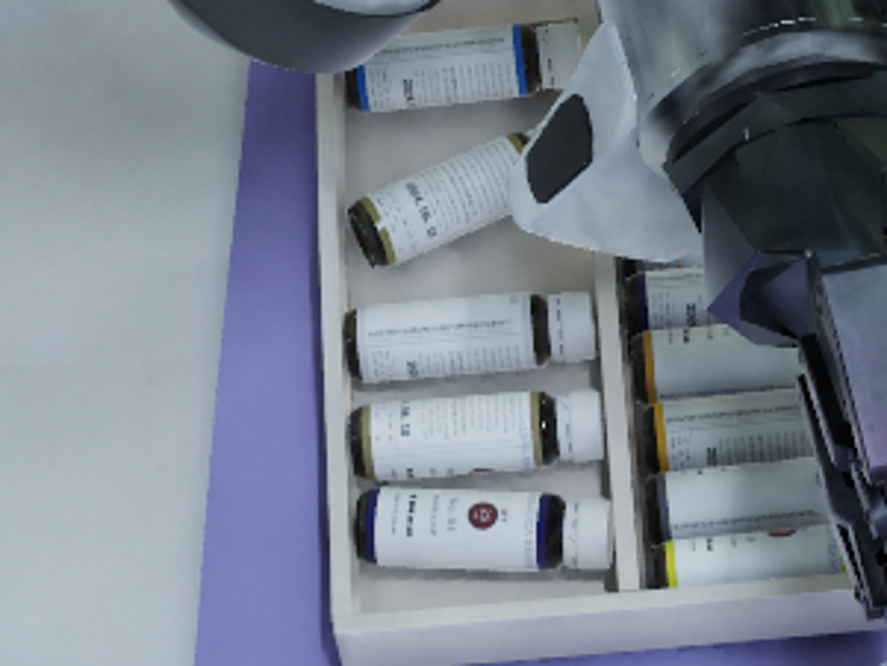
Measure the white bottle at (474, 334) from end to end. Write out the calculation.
Real size ≈ 6.4 cm
Endpoints: (344, 346), (547, 328)
Size in pixels = √((547 − 344)² + (346 − 328)²) = 204 px
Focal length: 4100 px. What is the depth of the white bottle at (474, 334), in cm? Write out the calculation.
Depth = focal length × real size ÷ size in pixels = 4100 × 6.4 ÷ 204 = 128.6 cm
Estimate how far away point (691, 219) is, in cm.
121.0
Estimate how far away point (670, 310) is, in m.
1.289
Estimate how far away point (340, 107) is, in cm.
135.7
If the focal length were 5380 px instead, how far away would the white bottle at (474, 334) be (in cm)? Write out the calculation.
Depth = focal length × real size ÷ size in pixels = 5380 × 6.4 ÷ 204 = 168.8 cm
